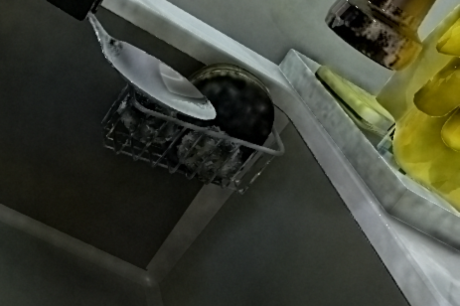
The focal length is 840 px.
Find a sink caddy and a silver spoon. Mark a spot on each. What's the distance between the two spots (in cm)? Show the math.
Sink caddy: pixel (132, 94), depth ≈ 68.8 cm
Silver spoon: pixel (130, 60), depth ≈ 38.0 cm
Difference across the image ≈ 3.7 cm
Depth difference = 68.8 − 38.0 = 30.8 cm
Distance = √(difference across the image² + depth difference²) = √(3.7² + 30.8²) = 31.0 cm
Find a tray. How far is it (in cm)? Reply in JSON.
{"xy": [373, 168], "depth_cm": 61.1}
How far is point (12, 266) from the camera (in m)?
0.698
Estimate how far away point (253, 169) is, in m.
0.749
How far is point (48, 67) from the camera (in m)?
0.713
